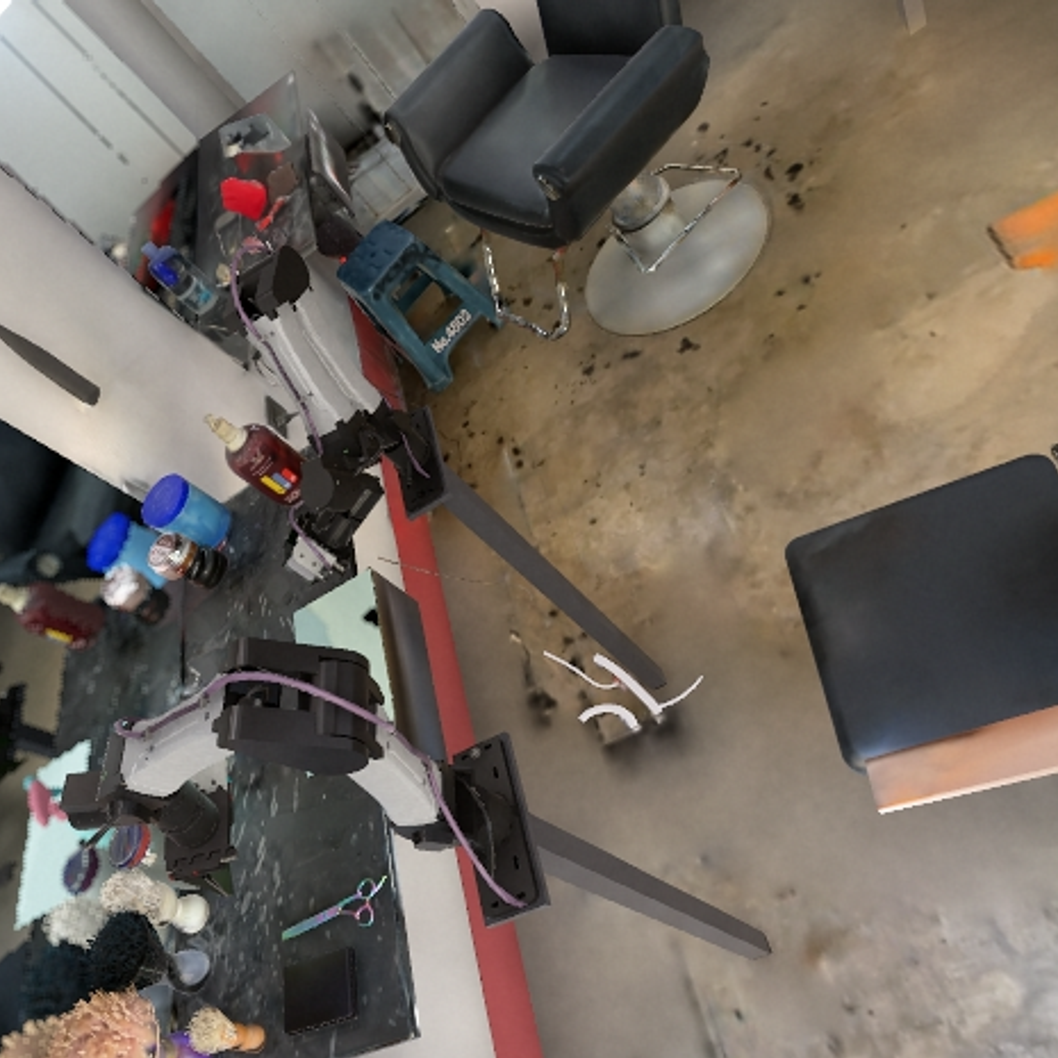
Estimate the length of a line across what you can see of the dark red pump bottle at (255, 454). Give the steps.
Real size: about 9.8 cm
Endpoints: (240, 477), (272, 430)
Size in the image = sqrt((272 - 240)^2 + (477 - 430)^2) = 57 px
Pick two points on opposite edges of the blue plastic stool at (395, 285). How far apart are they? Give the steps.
Real size: about 45.8 cm
Endpoints: (355, 250), (453, 336)
Size in the image = sqrt((453 - 355)^2 + (336 - 250)^2) = 130 px
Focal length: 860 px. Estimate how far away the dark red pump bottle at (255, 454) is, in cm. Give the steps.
Distance = focal length * real size / size in the image = 860 * 9.8 / 57 = 147.9 cm
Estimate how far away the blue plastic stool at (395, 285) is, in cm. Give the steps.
Distance = focal length * real size / size in the image = 860 * 45.8 / 130 = 303.0 cm
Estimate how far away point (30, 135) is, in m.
1.999
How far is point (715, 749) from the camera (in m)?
1.953
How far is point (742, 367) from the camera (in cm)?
238.0
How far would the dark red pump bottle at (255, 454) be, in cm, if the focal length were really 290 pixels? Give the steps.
Distance = focal length * real size / size in the image = 290 * 9.8 / 57 = 49.9 cm
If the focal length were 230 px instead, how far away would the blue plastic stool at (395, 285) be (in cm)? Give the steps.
Distance = focal length * real size / size in the image = 230 * 45.8 / 130 = 81.0 cm
